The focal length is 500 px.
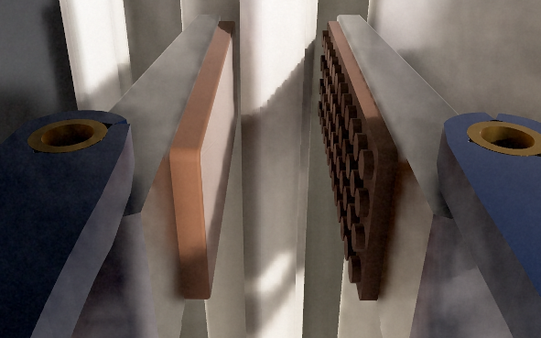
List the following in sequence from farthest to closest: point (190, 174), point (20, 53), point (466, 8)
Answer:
1. point (20, 53)
2. point (466, 8)
3. point (190, 174)

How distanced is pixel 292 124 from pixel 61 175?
0.062 m

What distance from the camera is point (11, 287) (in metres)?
0.025

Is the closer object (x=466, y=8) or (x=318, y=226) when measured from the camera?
(x=466, y=8)

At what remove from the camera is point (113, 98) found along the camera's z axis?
0.145 metres

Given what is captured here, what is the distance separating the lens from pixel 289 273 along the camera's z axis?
11.1 centimetres

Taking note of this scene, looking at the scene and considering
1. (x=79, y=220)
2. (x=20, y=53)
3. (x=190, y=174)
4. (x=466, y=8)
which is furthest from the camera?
(x=20, y=53)

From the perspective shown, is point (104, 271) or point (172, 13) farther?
point (172, 13)

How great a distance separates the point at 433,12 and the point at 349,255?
45 millimetres

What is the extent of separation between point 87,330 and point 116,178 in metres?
0.016

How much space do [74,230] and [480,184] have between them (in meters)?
0.026

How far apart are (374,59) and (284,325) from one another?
0.232ft

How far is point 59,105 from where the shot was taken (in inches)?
8.54

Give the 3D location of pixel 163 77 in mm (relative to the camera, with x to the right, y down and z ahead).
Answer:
(-14, -12, 64)

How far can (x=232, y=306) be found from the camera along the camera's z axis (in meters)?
0.154

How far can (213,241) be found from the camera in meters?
0.062

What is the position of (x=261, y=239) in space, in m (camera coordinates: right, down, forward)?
(-0.002, 0.014, 0.100)

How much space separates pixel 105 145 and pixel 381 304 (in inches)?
1.40

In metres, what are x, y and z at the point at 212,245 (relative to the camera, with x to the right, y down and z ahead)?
(-0.007, 0.009, 0.061)

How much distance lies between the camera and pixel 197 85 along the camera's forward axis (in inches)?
2.53

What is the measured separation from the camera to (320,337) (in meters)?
0.254

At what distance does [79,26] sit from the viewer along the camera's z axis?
130 mm

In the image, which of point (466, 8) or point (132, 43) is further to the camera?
point (132, 43)
